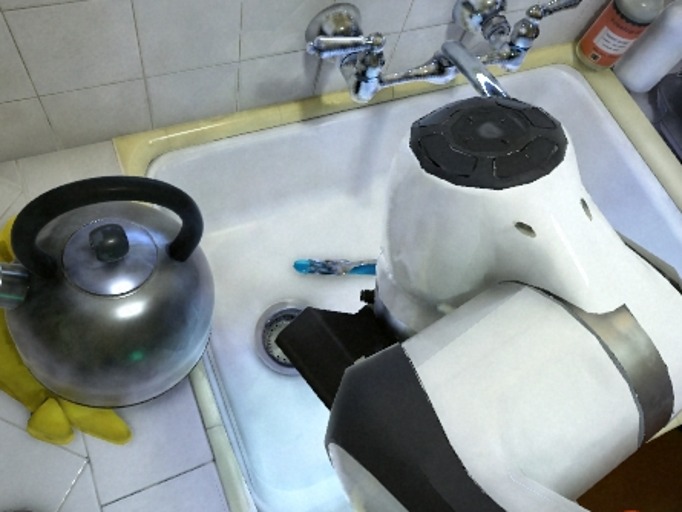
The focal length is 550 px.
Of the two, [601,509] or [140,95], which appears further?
[601,509]

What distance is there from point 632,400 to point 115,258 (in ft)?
1.228

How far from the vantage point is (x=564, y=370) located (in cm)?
21.9

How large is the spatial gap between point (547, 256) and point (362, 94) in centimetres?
42.7

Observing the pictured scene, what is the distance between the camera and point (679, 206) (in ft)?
2.726

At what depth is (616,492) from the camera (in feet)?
5.117

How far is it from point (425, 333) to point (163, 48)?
0.469 m

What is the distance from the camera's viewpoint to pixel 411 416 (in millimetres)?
208

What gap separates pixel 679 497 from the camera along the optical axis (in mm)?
1593

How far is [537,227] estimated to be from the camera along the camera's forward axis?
0.233 meters

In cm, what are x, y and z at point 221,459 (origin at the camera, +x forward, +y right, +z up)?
(54.6, -11.9, -20.2)

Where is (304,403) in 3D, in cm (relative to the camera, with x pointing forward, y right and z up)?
(76.0, -5.1, -20.4)

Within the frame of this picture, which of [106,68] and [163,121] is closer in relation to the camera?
[106,68]

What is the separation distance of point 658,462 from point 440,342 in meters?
1.736

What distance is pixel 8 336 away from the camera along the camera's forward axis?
21.13 inches

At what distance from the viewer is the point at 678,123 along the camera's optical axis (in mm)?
864

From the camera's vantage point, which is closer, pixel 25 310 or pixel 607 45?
pixel 25 310
